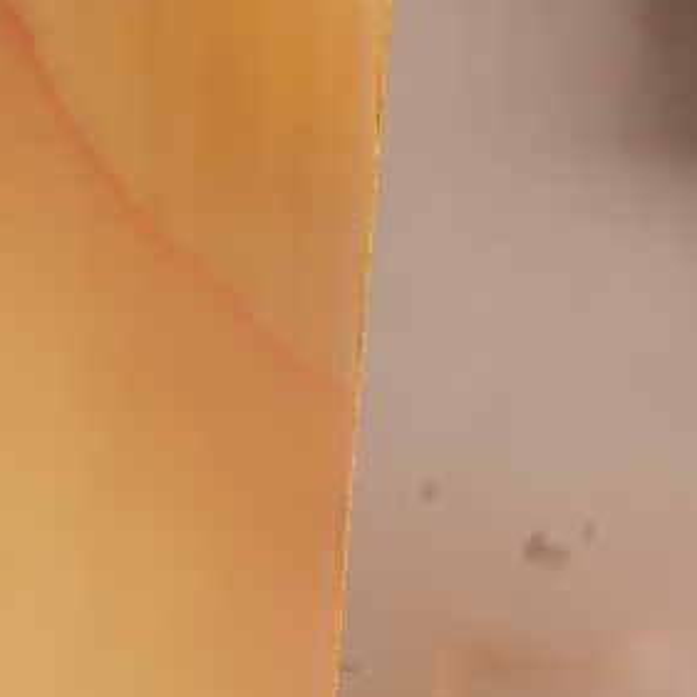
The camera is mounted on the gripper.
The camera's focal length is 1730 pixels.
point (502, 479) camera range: 105.7 centimetres
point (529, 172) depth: 98.1 centimetres
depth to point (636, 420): 103.7 centimetres
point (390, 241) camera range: 100.2 centimetres
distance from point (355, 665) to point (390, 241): 29.0 centimetres
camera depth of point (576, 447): 104.6 centimetres
